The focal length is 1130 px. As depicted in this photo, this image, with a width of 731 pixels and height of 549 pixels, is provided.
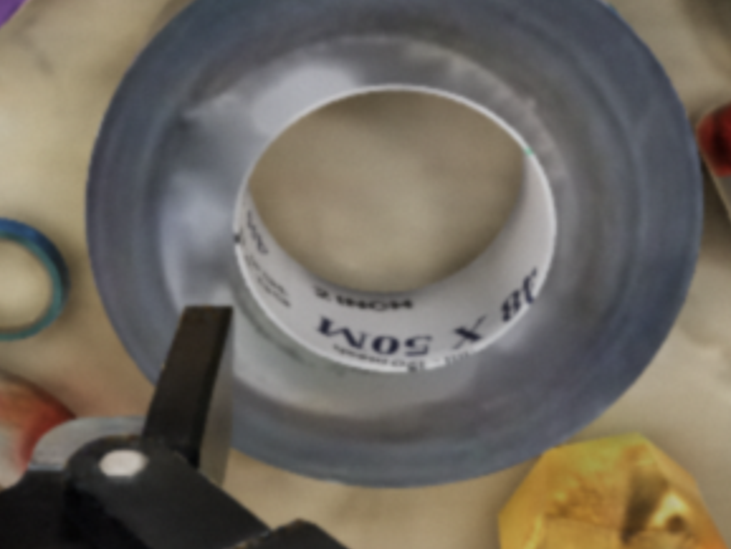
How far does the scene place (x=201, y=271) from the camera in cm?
28.2

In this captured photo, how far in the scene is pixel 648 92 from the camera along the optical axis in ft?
0.862

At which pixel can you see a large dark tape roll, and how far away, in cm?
(608, 282), 28.7 cm

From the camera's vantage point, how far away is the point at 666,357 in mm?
351

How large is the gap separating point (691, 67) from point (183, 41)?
144 millimetres

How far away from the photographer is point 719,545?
0.337 metres

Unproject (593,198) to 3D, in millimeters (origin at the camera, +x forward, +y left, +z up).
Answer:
(277, -55, 19)

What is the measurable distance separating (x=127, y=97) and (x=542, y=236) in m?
0.110

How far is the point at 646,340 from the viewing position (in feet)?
0.965

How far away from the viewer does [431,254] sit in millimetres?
334

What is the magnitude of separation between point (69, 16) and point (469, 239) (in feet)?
0.426

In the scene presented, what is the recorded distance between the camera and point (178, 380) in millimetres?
133

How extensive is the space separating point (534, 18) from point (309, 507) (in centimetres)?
18.7

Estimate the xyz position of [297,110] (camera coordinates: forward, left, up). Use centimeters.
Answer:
(26.3, 1.6, 3.9)

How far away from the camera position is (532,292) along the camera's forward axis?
0.289 meters
